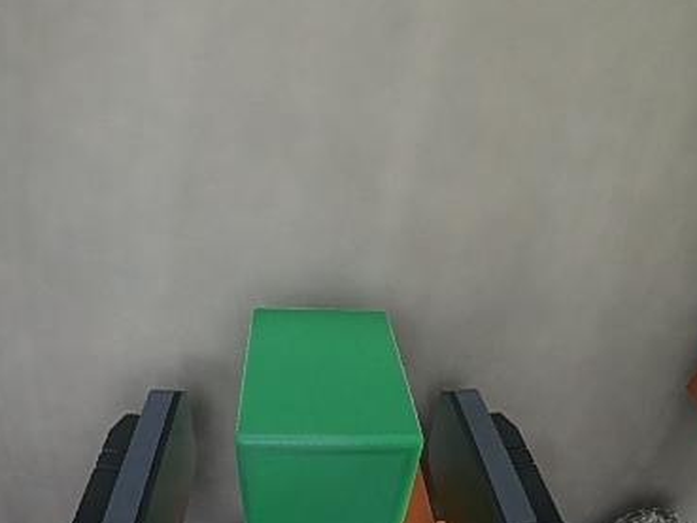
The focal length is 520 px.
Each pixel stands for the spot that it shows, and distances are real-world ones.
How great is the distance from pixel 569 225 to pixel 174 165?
81mm

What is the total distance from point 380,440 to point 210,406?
2.27 inches

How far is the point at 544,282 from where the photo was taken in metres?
0.110

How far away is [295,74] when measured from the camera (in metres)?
0.087

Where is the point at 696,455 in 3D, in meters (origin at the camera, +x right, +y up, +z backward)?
(0.125, -0.065, -0.146)

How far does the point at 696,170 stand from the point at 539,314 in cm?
5.2

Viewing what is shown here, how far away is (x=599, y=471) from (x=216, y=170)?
5.55 inches

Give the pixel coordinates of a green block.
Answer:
(310, 420)

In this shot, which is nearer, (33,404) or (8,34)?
(8,34)

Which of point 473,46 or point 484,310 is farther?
point 484,310

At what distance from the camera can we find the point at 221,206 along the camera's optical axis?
0.096m

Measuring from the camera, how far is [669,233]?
0.353ft

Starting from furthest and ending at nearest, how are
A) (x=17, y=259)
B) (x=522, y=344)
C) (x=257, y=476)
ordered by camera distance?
(x=522, y=344)
(x=17, y=259)
(x=257, y=476)

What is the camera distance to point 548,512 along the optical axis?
75 mm

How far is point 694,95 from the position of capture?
0.094m

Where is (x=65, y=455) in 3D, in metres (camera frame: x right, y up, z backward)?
(-0.077, -0.053, -0.119)

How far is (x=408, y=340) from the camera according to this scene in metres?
0.112

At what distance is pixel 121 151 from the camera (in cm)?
8.9
